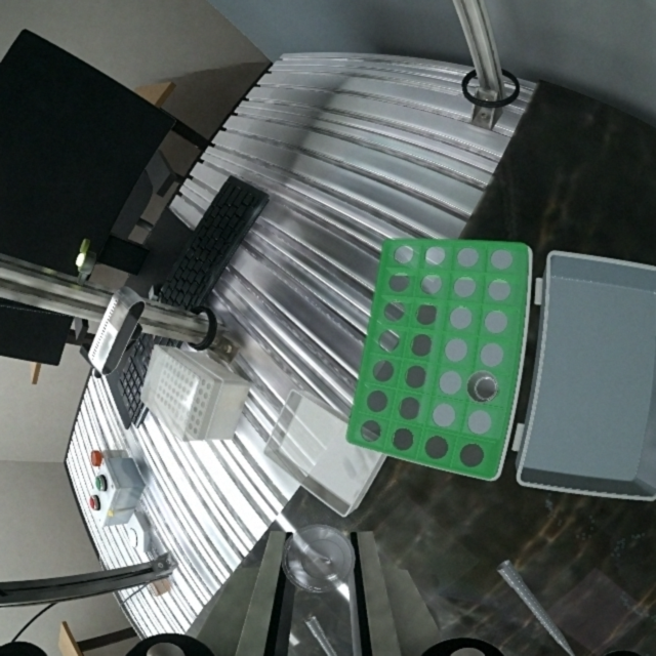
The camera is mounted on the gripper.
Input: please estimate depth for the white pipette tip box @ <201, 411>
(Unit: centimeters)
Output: 34.8 cm or so.
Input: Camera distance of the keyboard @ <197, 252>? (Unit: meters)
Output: Somewhere near 0.486 m.
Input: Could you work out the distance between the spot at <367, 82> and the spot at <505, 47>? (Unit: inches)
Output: About 8.4 in.
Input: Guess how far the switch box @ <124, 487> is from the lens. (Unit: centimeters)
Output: It's 45.5 cm away.
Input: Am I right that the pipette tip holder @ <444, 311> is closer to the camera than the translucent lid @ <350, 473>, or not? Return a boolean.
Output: true
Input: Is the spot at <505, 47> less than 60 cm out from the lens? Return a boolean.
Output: true
